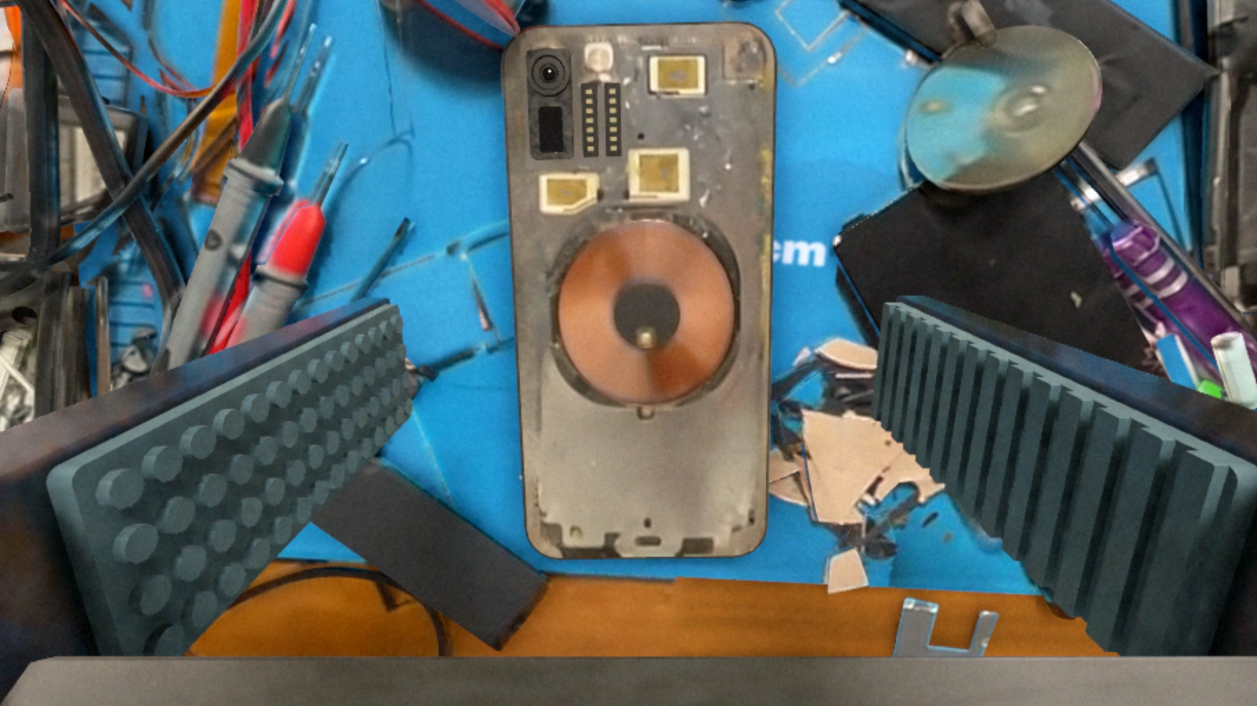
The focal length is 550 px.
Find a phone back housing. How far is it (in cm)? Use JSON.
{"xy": [611, 382], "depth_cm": 15.8}
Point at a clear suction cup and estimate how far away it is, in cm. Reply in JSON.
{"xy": [997, 119], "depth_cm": 13.9}
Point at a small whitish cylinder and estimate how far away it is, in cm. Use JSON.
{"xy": [1235, 383], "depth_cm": 14.5}
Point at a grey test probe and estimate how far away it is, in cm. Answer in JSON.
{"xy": [293, 263], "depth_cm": 15.2}
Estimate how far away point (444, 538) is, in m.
0.173
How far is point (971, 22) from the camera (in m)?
0.140
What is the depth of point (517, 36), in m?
0.144
